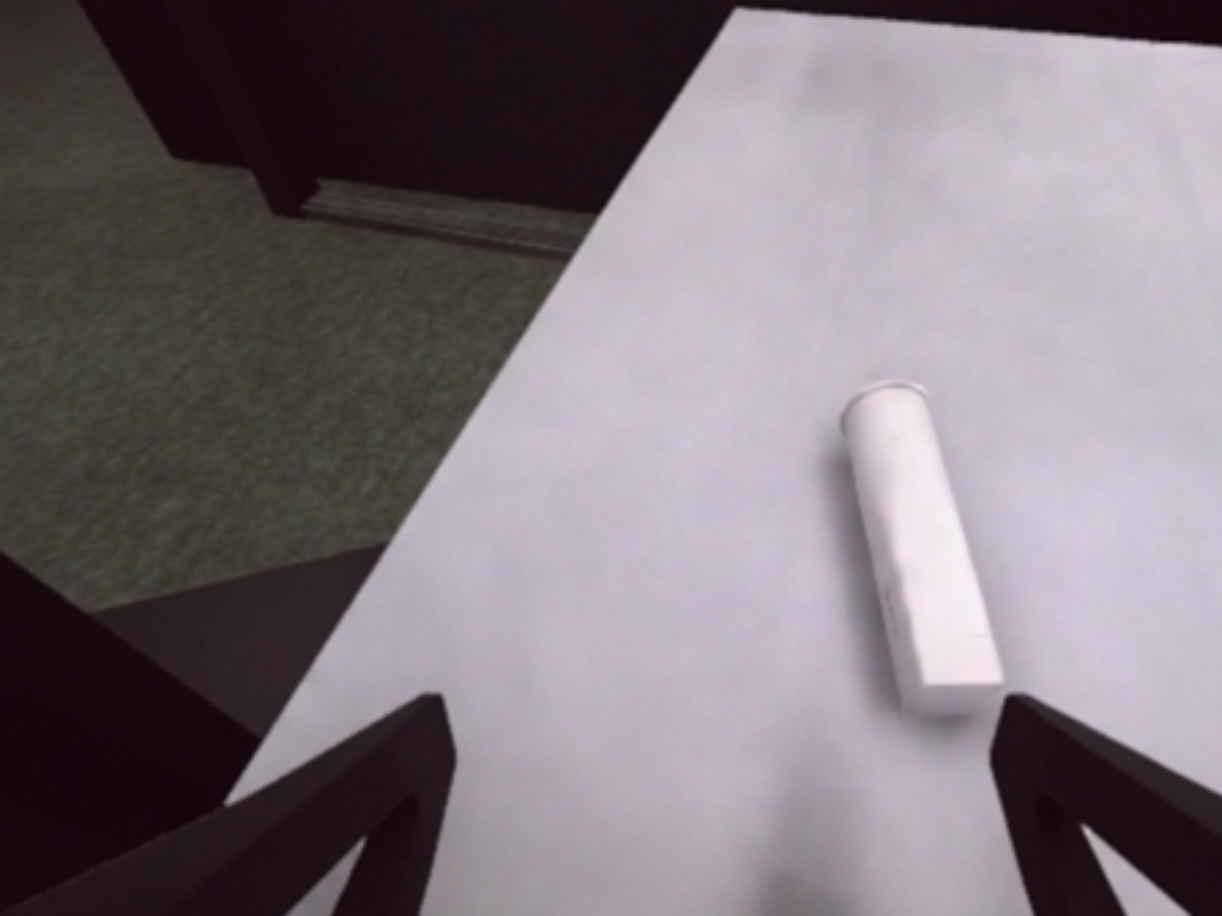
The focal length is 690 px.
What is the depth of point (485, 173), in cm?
139.7
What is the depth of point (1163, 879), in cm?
6.9
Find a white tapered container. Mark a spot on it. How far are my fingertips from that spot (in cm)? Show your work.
Where the fingertips would meet: at (723, 725), depth ≈ 10.6 cm
White tapered container: at (881, 441), depth ≈ 17.9 cm
Ahead = object depth − fingertip depth = 17.9 − 10.6 = 7.3 cm
Right of the fingertips ≈ 4.4 cm
Down from the fingertips ≈ -5.6 cm
Distance = √(ahead² + right² + down²) = √(7.3² + 4.4² + (-5.6)²) = 10.2 cm
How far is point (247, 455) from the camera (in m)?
1.065
